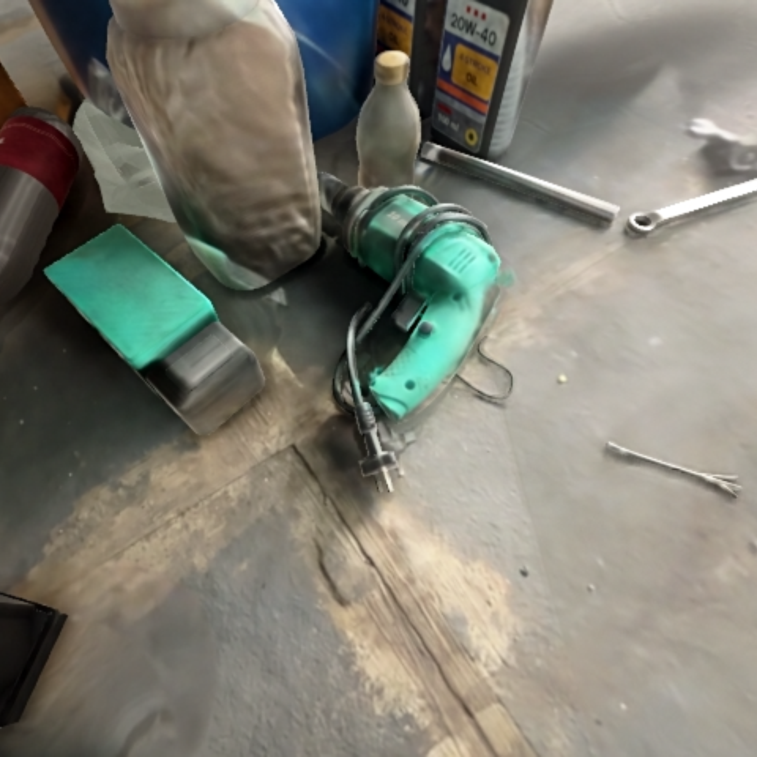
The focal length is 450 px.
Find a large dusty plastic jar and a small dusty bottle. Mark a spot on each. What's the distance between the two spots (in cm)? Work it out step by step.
Large dusty plastic jar: pixel (232, 125), depth: about 30.4 cm
Small dusty bottle: pixel (380, 117), depth: about 38.4 cm
Gap in the image plane: about 12.0 cm
Depth gap = 38.4 - 30.4 = 8.0 cm
Distance = sqrt(gap in the image plane^2 + depth gap^2) = sqrt(12.0^2 + 8.0^2) = 14.4 cm
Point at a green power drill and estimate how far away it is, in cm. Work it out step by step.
Location: (466, 292)
Edges: (384, 412), (479, 238)
Span in pixels = sqrt((479 - 384)^2 + (412 - 238)^2) = 198 px
Physical span: about 17.1 cm
Distance from the camera = focal length * physical span / span in pixels = 450 * 17.1 / 198 = 38.9 cm
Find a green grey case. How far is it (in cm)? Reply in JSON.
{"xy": [167, 352], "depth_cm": 35.2}
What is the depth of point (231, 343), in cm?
35.9
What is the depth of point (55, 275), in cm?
37.4
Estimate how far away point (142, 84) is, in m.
0.284
